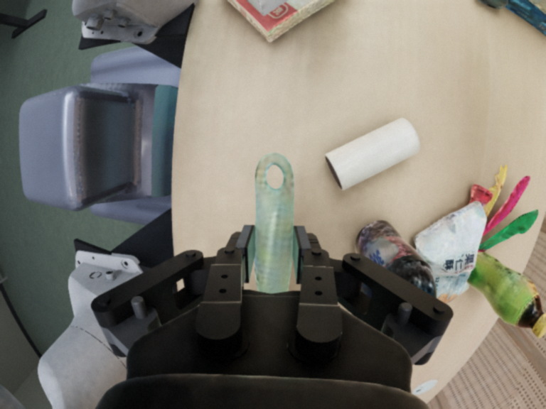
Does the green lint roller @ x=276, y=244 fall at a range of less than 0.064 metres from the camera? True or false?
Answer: false
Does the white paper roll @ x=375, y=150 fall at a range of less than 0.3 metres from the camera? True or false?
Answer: true
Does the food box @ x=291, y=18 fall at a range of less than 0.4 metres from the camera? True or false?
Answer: true
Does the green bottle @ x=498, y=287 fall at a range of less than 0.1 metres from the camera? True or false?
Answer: false
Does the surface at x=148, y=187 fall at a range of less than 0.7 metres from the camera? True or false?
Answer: true
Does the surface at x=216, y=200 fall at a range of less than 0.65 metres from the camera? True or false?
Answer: true
